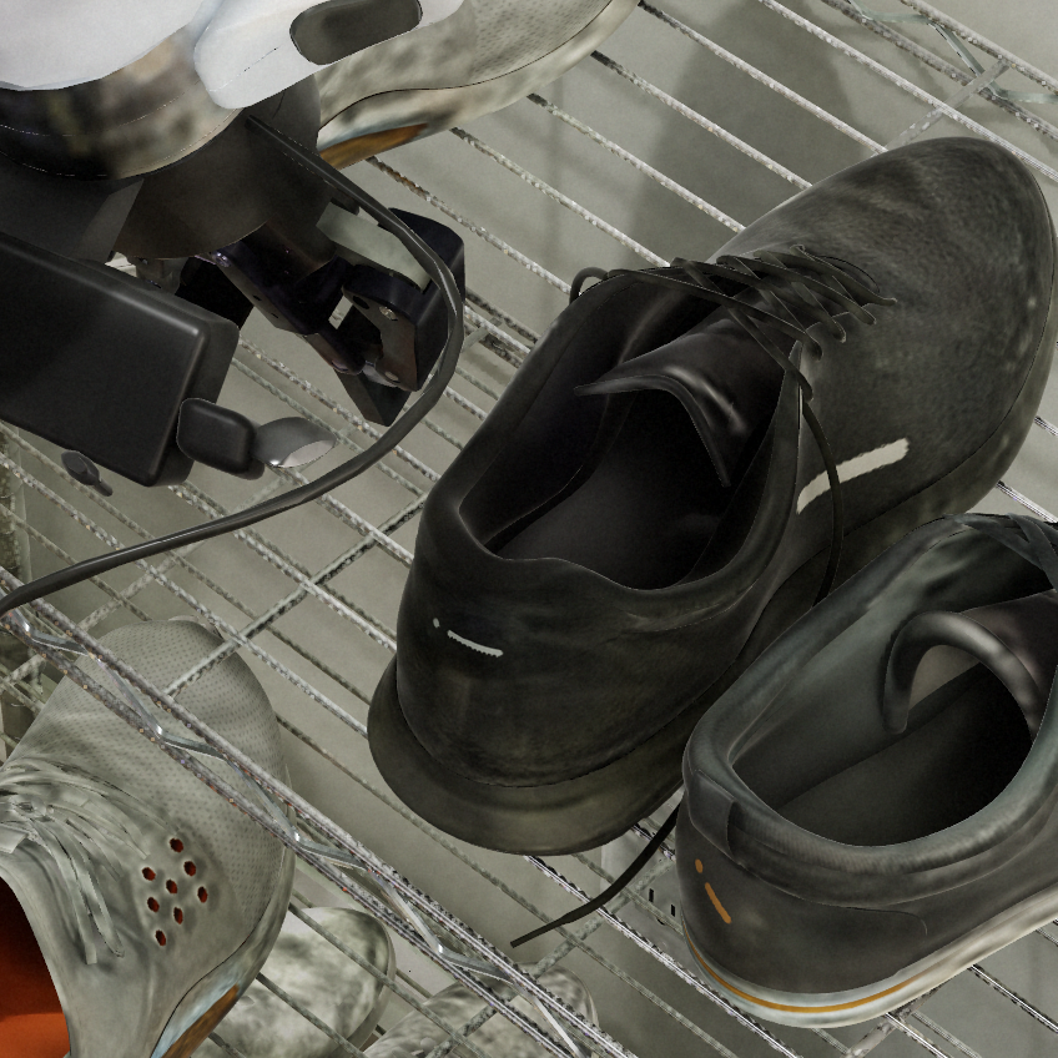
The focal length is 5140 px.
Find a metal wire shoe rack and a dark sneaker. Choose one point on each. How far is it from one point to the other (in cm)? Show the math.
Metal wire shoe rack: at (20, 688), depth ~ 255.9 cm
Dark sneaker: at (860, 779), depth ~ 151.3 cm
Gap across the image ~ 33.0 cm
Depth gap = 255.9 - 151.3 = 104.6 cm
Straight-line distance = sqrt(gap across the image**2 + depth gap**2) = sqrt(33.0**2 + 104.6**2) = 109.7 cm
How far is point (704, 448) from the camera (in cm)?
159.8
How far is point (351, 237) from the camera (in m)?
1.323
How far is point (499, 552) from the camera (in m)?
1.545
